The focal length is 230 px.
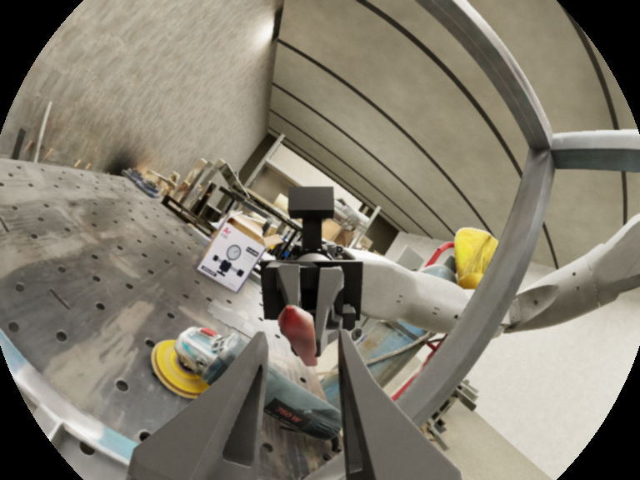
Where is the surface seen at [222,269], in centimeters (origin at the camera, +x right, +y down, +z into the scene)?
(-27.7, 8.4, 61.9)

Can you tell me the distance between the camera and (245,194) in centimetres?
145.8

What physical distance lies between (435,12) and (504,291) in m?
0.23

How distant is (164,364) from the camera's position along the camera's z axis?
227mm

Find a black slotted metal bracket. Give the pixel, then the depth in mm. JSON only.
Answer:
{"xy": [167, 201], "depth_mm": 916}

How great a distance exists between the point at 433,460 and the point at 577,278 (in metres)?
0.49

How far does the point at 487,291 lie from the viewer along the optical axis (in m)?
0.15

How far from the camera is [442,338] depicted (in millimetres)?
705

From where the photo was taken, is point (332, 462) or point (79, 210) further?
point (79, 210)

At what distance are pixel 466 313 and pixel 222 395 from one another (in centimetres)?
17.7

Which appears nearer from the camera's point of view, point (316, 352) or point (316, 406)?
point (316, 352)

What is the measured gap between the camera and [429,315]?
345 mm

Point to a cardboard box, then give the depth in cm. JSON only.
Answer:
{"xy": [228, 251], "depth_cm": 61.4}

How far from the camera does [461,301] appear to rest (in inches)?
14.11

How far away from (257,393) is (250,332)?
0.46 m

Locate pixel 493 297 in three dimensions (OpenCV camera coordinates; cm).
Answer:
(13.3, 4.4, 13.9)

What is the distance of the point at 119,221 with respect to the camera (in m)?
0.48

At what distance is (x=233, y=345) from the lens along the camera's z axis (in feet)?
0.83

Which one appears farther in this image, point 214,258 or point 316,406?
point 214,258
